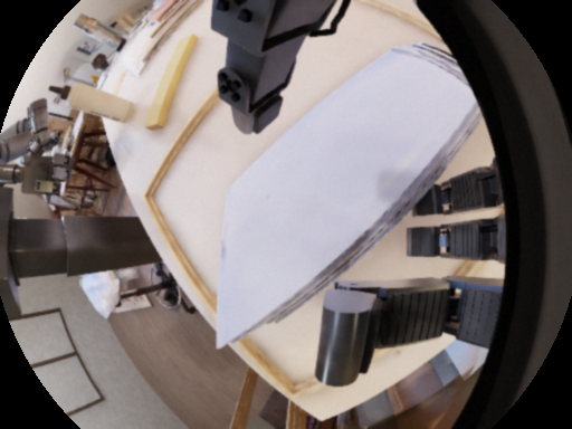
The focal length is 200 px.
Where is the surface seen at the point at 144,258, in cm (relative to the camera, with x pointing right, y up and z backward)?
(-51.9, -16.2, -61.6)

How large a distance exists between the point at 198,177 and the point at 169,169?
0.076m

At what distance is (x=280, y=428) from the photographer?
88.1 cm

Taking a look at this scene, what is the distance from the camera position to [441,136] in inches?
4.20

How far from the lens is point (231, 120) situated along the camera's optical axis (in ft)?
0.841

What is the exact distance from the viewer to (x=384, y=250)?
0.190 metres

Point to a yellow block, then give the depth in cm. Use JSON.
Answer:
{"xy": [161, 111], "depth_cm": 29.1}

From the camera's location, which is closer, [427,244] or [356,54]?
[427,244]

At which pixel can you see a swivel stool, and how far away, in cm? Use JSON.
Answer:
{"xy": [170, 283], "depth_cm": 138.1}

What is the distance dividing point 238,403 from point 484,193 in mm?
1463

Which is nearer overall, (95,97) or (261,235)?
(261,235)

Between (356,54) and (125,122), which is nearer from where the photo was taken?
(356,54)

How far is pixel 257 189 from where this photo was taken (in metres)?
0.196

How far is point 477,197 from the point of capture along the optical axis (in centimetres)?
8.2

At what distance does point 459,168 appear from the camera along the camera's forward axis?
0.161 metres

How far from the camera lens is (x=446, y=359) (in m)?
0.494

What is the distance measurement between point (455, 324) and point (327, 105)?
0.672ft

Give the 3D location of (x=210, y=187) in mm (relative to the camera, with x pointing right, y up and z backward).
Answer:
(-103, 37, -264)

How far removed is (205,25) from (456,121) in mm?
527
